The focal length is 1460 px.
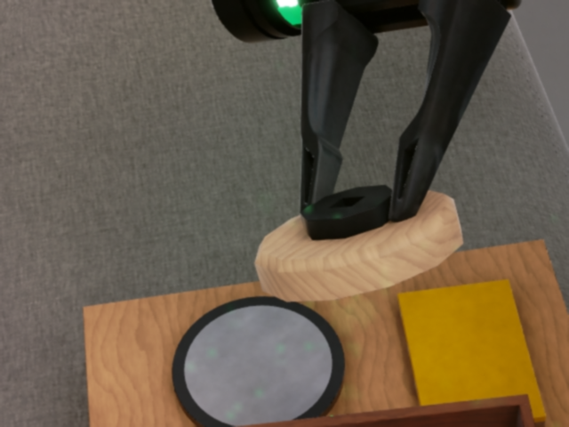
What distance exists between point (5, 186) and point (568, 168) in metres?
0.326

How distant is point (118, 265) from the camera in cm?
75.6

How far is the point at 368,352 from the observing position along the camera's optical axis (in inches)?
24.14

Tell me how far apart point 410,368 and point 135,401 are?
11.5 centimetres

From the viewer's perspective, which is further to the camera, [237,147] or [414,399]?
[237,147]

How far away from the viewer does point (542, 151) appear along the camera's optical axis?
33.48 inches

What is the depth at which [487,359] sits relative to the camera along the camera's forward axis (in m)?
0.598

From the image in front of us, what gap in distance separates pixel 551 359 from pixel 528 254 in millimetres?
56

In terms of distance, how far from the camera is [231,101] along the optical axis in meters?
0.838

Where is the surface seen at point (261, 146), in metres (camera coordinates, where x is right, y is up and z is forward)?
(-0.013, 0.037, 0.812)

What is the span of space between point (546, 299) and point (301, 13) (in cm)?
19.1

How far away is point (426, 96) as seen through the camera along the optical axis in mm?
462

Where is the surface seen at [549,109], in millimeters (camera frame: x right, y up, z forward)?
(165, 64, 907)

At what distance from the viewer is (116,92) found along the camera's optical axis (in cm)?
84.8

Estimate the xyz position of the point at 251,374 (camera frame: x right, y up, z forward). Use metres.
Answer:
(-0.014, -0.066, 0.604)

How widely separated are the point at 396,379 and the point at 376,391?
0.010m

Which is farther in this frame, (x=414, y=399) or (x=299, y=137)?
(x=299, y=137)

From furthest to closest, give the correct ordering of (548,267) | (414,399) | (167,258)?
(167,258) > (548,267) > (414,399)

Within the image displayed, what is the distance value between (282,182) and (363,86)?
0.094 meters

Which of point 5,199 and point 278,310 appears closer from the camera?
point 278,310

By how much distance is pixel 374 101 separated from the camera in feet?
2.762

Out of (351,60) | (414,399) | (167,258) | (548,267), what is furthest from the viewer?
(167,258)

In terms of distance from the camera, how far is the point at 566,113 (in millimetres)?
1320
